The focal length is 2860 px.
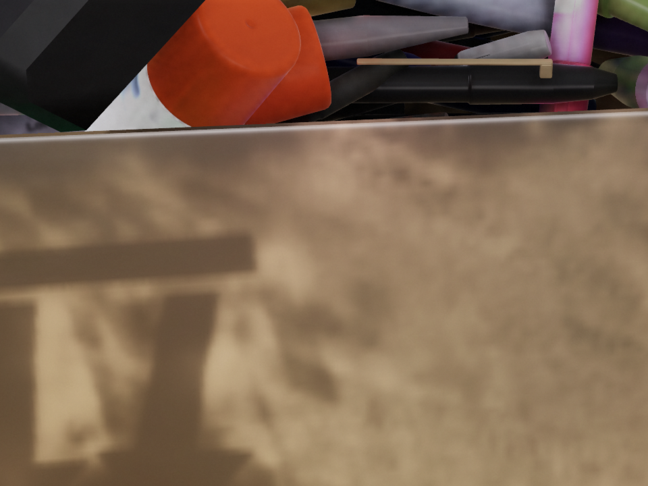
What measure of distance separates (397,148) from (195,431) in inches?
3.07

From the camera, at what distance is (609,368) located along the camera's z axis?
0.591 metres

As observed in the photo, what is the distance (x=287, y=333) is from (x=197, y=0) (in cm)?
7.1

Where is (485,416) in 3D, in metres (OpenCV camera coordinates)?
(0.034, 0.036, 0.595)

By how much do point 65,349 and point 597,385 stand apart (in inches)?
4.36

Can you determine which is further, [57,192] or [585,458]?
[585,458]

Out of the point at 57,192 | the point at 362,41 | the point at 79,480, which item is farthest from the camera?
the point at 362,41

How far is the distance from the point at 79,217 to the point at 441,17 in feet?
0.539

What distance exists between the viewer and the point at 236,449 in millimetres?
594

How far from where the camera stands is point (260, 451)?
1.952ft

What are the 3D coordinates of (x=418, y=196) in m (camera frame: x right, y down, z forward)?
(0.019, -0.009, 0.563)

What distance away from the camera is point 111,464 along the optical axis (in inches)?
23.35

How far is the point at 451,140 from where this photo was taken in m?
0.557

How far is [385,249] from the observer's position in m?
0.570

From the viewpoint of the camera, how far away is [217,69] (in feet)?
1.974

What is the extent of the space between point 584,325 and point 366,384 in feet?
0.152

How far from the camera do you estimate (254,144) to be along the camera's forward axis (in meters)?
0.553

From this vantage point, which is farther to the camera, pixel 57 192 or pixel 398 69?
pixel 398 69

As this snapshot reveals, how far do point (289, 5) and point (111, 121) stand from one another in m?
0.076

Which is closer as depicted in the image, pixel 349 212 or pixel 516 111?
pixel 349 212

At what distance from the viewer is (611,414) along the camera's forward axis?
598 millimetres

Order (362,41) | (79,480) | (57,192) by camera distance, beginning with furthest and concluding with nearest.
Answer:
(362,41)
(79,480)
(57,192)

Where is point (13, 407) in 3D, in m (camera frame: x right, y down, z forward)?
(-0.063, 0.034, 0.582)
